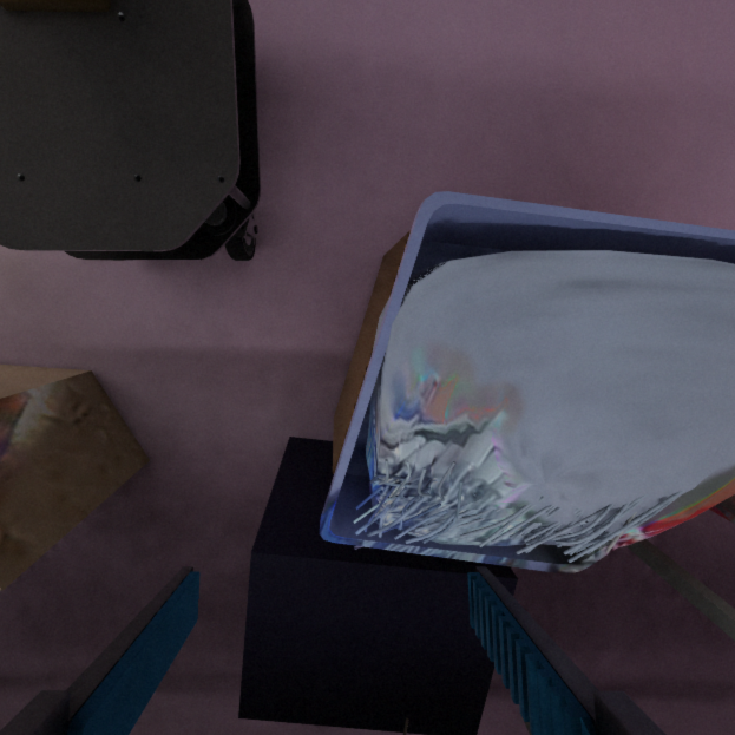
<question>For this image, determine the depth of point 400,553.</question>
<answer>63.4 centimeters</answer>
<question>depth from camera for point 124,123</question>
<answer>43.4 centimeters</answer>
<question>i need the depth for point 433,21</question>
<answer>78.3 centimeters</answer>
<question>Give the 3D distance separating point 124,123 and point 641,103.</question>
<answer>127.7 centimeters</answer>
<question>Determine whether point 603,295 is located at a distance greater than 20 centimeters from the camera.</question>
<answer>yes</answer>
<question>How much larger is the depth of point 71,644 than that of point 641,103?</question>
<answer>23.0 centimeters</answer>
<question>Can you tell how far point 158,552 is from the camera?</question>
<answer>107.0 centimeters</answer>
